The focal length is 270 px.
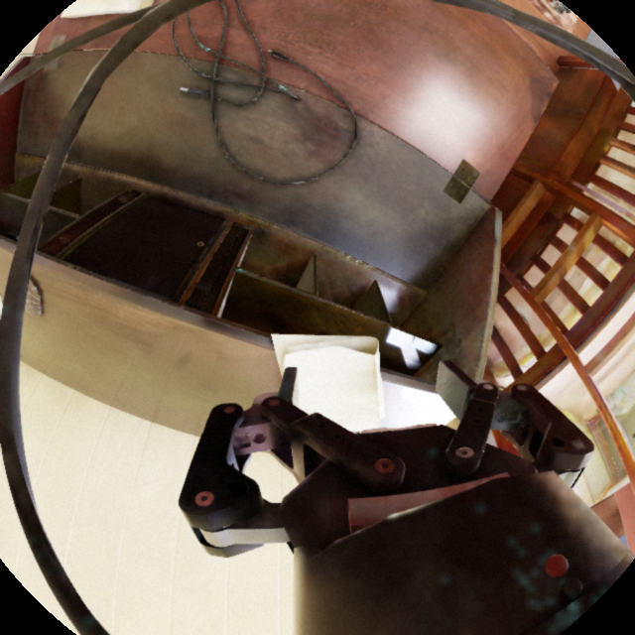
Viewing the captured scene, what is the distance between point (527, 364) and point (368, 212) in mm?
741

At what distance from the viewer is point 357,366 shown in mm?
269

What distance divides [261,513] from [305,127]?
0.43 m

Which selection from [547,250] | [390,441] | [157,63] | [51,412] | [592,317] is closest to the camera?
[390,441]

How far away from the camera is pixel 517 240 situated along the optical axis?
0.94m

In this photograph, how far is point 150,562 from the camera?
0.23 m

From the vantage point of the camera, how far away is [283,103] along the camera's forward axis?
30.9 cm

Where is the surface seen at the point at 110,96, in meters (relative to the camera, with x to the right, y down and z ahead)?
(-0.339, -0.362, 0.252)

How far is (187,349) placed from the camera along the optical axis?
26.1 cm

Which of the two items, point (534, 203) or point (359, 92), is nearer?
point (359, 92)

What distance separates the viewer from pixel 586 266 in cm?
53.4

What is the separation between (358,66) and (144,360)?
0.48 m

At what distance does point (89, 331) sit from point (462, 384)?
35.9 centimetres

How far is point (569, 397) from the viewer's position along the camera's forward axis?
0.95 meters

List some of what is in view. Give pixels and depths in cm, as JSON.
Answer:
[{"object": "black cable", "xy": [196, 91], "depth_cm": 27.1}]

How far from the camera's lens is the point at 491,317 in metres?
0.37

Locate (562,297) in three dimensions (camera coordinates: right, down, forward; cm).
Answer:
(78.7, -6.5, 63.5)

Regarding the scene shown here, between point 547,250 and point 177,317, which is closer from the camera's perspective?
point 177,317
